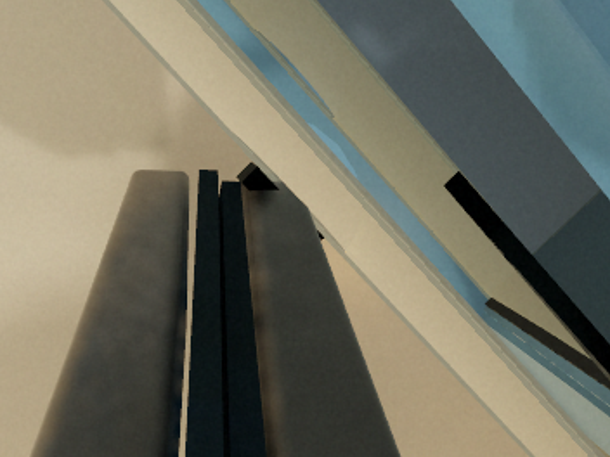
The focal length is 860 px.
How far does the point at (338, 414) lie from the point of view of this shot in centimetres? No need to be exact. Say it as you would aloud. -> Five centimetres.
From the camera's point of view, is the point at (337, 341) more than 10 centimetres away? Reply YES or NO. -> NO.
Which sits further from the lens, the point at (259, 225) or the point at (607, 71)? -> The point at (259, 225).
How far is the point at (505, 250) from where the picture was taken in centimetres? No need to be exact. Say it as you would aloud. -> Ten centimetres.
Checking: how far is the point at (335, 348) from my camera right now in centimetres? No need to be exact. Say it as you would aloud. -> Six centimetres.
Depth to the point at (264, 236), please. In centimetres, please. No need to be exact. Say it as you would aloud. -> Seven centimetres.
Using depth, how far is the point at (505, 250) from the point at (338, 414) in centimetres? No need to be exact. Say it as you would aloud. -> Five centimetres.
